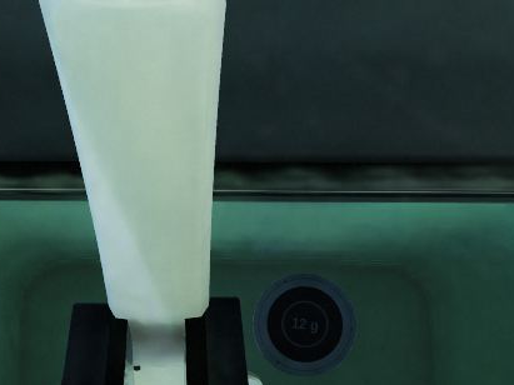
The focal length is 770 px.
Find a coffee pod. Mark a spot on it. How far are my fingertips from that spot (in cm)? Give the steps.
Where the fingertips would meet: at (160, 346), depth ≈ 10.8 cm
Coffee pod: at (323, 321), depth ≈ 37.6 cm
Forward = object depth - fingertip depth = 37.6 - 10.8 = 26.8 cm
Right of the fingertips ≈ 7.2 cm
Down from the fingertips ≈ 2.2 cm
Distance = √(forward² + right² + down²) = √(26.8² + 7.2² + 2.2²) = 27.8 cm
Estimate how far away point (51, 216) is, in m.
0.306
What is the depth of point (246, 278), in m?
0.423
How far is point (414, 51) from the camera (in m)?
0.181
